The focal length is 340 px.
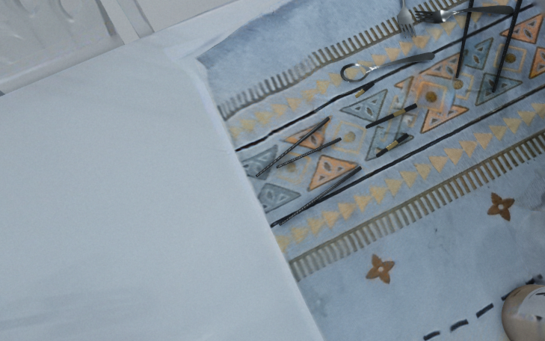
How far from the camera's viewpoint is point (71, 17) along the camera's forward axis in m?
0.60

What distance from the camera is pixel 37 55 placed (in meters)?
0.62

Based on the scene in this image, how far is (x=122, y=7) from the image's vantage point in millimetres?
612

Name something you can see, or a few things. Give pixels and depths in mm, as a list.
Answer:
- silver fork (443, 16): 564 mm
- black chopstick (301, 209): 501 mm
- silver spoon (427, 57): 549 mm

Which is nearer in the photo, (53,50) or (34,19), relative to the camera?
(34,19)

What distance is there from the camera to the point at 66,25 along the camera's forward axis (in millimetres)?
607

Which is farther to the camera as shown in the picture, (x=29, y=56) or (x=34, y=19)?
(x=29, y=56)

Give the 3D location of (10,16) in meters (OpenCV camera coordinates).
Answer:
(-0.442, -0.259, 0.563)

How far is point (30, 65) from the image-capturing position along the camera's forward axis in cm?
62.9

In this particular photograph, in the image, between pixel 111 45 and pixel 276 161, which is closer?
pixel 276 161

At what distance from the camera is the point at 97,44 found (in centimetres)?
64.8

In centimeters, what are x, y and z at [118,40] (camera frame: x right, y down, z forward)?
(-30.4, -25.8, 65.9)

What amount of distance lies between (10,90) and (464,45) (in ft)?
2.73

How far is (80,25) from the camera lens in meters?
0.61

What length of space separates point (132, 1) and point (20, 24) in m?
0.19

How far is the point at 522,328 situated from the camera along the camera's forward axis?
1.368 ft

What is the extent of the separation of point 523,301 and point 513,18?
446 millimetres

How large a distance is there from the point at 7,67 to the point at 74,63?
0.363 feet
